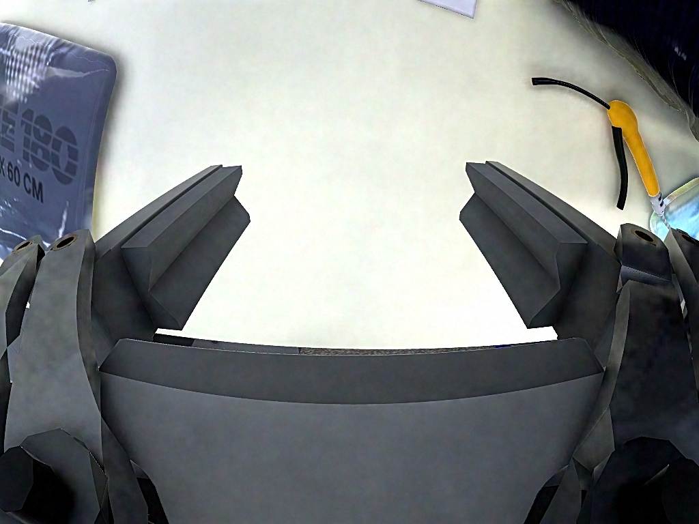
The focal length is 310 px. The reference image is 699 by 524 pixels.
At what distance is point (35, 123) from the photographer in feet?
0.698

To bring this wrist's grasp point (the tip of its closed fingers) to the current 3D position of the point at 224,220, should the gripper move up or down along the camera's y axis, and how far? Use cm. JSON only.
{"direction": "down", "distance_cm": 1.7}

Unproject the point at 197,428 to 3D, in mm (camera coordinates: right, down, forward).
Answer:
(-12, 13, 19)

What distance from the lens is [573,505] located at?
1.0 centimetres

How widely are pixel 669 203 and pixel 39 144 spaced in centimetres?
88.4

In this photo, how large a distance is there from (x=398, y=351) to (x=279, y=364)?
166.7 centimetres

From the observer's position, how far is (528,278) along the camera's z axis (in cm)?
6.1

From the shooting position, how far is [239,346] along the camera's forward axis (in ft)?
3.280

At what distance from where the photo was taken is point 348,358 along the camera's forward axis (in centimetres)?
2.6

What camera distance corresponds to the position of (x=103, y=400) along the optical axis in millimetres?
20

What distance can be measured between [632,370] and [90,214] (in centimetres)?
47.4

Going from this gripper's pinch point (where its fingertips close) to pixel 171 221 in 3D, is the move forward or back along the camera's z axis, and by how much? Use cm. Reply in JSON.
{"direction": "back", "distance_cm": 5.2}

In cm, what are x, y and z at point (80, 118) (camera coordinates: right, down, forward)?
(-30.5, -16.3, 22.2)

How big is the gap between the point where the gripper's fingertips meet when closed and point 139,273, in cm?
7.9

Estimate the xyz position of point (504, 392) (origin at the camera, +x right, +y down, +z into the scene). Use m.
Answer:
(0.013, 0.011, 0.021)

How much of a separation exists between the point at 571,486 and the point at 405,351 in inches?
66.40

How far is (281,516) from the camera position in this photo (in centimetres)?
1.4

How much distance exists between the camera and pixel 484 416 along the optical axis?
2.0 centimetres

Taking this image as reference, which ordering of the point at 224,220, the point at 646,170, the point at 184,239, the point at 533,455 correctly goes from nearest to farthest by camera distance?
the point at 533,455, the point at 184,239, the point at 224,220, the point at 646,170

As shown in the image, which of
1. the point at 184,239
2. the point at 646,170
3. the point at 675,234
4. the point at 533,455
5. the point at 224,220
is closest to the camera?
the point at 533,455

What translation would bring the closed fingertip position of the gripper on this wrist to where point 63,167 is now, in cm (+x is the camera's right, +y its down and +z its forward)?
(-36.1, -8.9, 14.2)

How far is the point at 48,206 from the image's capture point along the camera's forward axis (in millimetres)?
278

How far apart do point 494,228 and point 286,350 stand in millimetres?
1003

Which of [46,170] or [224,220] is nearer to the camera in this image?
[224,220]

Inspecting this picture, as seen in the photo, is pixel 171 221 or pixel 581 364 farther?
pixel 171 221

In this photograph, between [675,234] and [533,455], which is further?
[675,234]

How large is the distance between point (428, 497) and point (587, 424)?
14 mm
